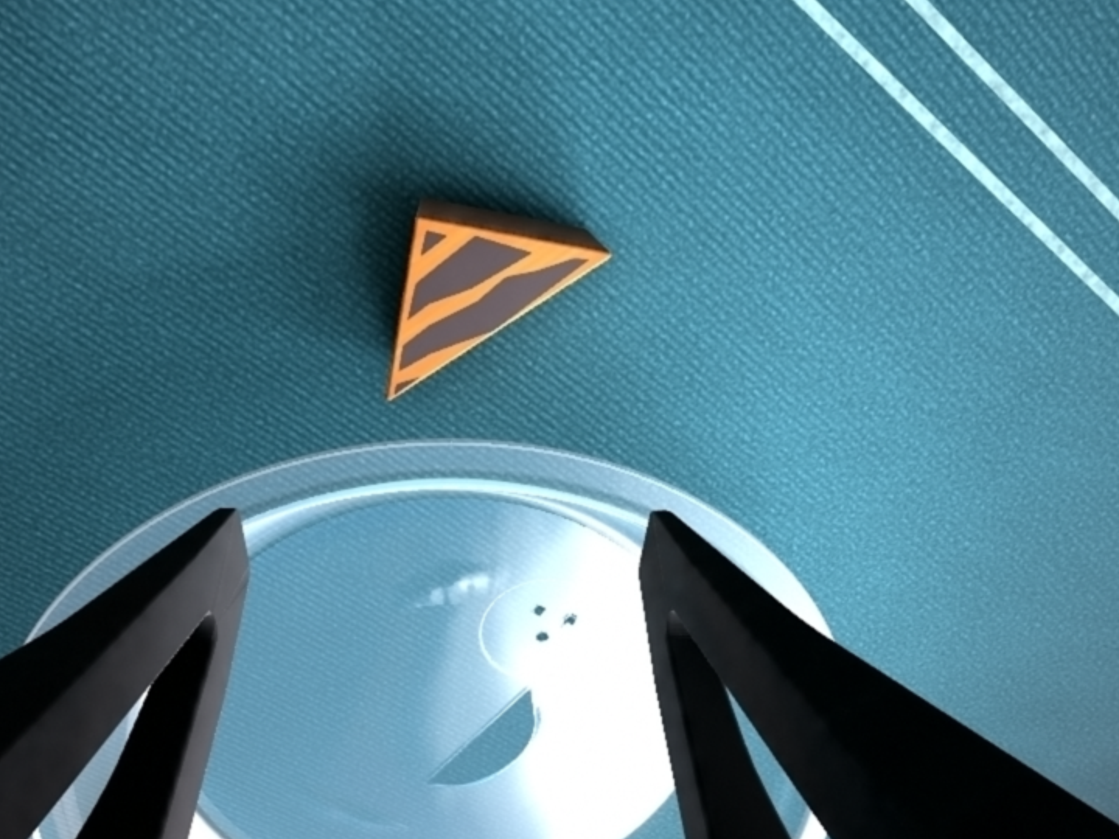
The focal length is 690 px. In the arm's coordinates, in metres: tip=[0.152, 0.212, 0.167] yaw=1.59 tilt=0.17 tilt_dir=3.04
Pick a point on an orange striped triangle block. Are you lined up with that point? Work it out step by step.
Orange striped triangle block: at (477, 266)
Spot straight below the gripper: (448, 362)
Error right in the image ≈ 0.006 m
Error up in the image ≈ 0.032 m
Image right, in the arm's axes = (cos(yaw), sin(yaw)) = (cos(1.59), sin(1.59)) = (-0.019, 1.000)
Image up, in the arm's axes = (-sin(yaw), cos(yaw)) = (-1.000, -0.019)
Move = error right · image right + error up · image up = 0.006 · (-0.019, 1.000) + 0.032 · (-1.000, -0.019) = (-0.032, 0.005) m
Target = tip + move = (0.152, 0.212) + (-0.032, 0.005) = (0.120, 0.217) m
Distance to move = √((-0.032)² + 0.005²) = 0.032 m
Lined up (within 0.02 m)? 0.032 ≥ 0.02, so no
